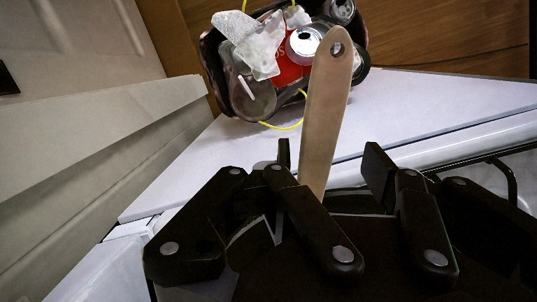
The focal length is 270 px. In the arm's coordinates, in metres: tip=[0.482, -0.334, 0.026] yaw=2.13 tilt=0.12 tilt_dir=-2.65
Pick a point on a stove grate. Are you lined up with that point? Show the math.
Stove grate: pixel (522, 147)
Spot straight below the gripper: (323, 149)
Offset right in the picture ≈ 0.211 m
Offset up in the picture ≈ -0.017 m
Picture right, in the arm's axes = (cos(yaw), sin(yaw)) = (cos(2.13), sin(2.13)) = (-0.531, 0.848)
Picture up, in the arm's axes = (-sin(yaw), cos(yaw)) = (-0.848, -0.531)
Move = offset right · picture right + offset up · picture up = 0.211 · (-0.531, 0.848) + (-0.017) · (-0.848, -0.531) = (-0.098, 0.188) m
New position = tip + move = (0.482, -0.334) + (-0.098, 0.188) = (0.384, -0.146) m
Length of the move = √((-0.098)² + 0.188²) = 0.212 m
Lined up (within 0.02 m)? 0.212 ≥ 0.02, so no
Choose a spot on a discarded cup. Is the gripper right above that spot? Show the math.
Discarded cup: pixel (253, 108)
Spot straight below the gripper: (323, 149)
Offset right in the picture ≈ -0.069 m
Offset up in the picture ≈ -0.033 m, ignoring height (the point only appears above the landing spot because of the viewpoint)
Picture right, in the arm's axes = (cos(yaw), sin(yaw)) = (cos(2.13), sin(2.13)) = (-0.531, 0.848)
Picture up, in the arm's axes = (-sin(yaw), cos(yaw)) = (-0.848, -0.531)
Move = offset right · picture right + offset up · picture up = -0.069 · (-0.531, 0.848) + (-0.033) · (-0.848, -0.531) = (0.065, -0.041) m
New position = tip + move = (0.482, -0.334) + (0.065, -0.041) = (0.547, -0.375) m
Length of the move = √(0.065² + (-0.041)²) = 0.077 m
Lined up (within 0.02 m)? 0.077 ≥ 0.02, so no
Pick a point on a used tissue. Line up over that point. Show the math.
Used tissue: pixel (265, 45)
Spot straight below the gripper: (323, 149)
Offset right in the picture ≈ -0.050 m
Offset up in the picture ≈ 0.075 m
Picture right, in the arm's axes = (cos(yaw), sin(yaw)) = (cos(2.13), sin(2.13)) = (-0.531, 0.848)
Picture up, in the arm's axes = (-sin(yaw), cos(yaw)) = (-0.848, -0.531)
Move = offset right · picture right + offset up · picture up = -0.050 · (-0.531, 0.848) + 0.075 · (-0.848, -0.531) = (-0.037, -0.082) m
New position = tip + move = (0.482, -0.334) + (-0.037, -0.082) = (0.445, -0.416) m
Length of the move = √((-0.037)² + (-0.082)²) = 0.090 m
Lined up already (within 0.02 m)? 0.090 ≥ 0.02, so no
